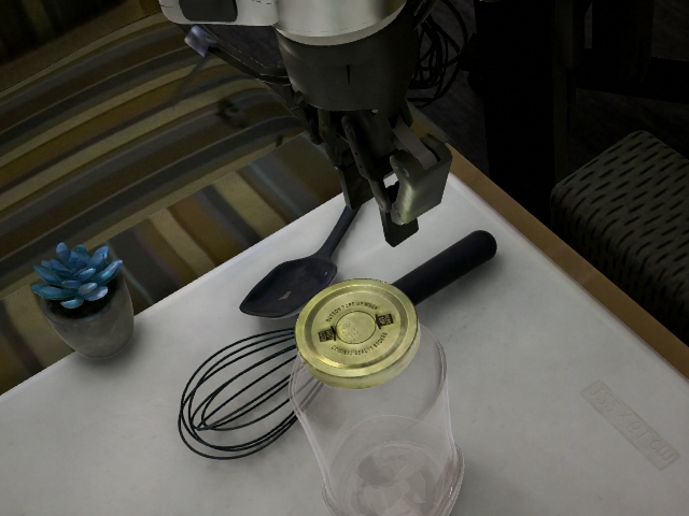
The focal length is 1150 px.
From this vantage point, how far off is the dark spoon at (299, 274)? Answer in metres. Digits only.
0.852
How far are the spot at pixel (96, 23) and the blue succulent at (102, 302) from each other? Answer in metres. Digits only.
0.858
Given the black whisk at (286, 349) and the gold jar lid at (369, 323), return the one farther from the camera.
black whisk
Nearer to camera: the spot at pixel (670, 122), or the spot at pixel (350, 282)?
spot at pixel (350, 282)
